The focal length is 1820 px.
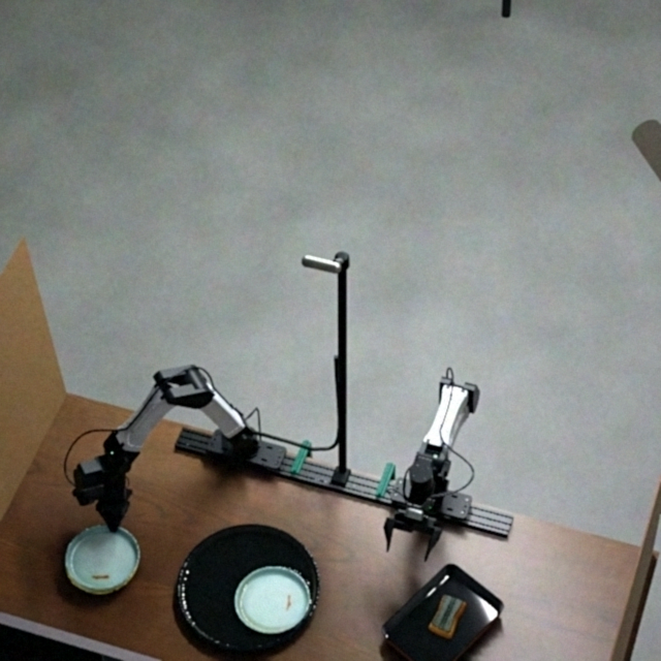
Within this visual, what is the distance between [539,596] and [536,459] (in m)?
1.167

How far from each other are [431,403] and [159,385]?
1561 millimetres

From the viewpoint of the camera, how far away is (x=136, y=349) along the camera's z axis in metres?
5.927

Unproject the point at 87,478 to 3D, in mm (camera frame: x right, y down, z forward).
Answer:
(-595, 363, 4450)

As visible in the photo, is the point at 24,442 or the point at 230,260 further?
the point at 230,260

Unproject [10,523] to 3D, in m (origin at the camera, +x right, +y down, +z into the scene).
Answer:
(-0.820, 0.494, 4.667)

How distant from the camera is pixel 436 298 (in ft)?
19.700

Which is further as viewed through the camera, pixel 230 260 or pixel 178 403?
pixel 230 260

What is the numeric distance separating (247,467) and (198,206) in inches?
69.37

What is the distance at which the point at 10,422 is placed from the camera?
4579mm

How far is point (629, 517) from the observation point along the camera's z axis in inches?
215.38

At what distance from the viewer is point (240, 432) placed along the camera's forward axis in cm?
459.0

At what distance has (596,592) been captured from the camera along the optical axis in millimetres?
4480

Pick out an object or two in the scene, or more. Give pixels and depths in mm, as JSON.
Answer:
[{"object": "round black tray", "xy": [221, 569], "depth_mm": 4544}, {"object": "light blue plate", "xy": [275, 586], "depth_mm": 4518}, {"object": "rectangular black tray", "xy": [459, 584], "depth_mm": 4498}]

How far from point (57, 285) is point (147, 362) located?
459 mm

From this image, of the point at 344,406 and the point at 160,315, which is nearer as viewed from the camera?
the point at 344,406

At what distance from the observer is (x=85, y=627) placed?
14.688 feet

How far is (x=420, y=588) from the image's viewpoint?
4.506 m
